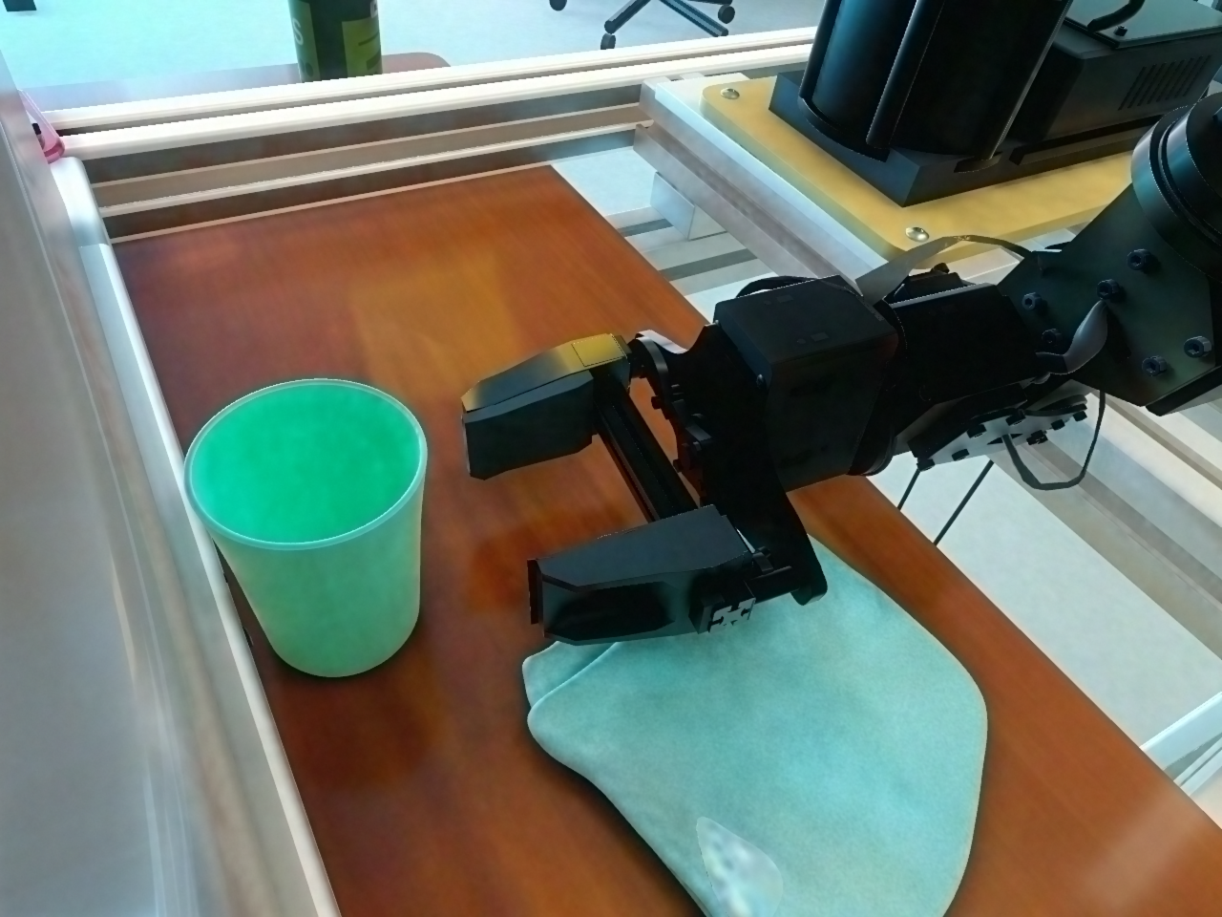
How wide should I open the fingers to get around the mint green cup, in centimetres? -> 4.7 cm
How long is the mint green cup, in centimetres? -> 7.2 cm
Tell me the distance from the viewpoint to the mint green cup. Answer in centimetres. -> 20.5 cm
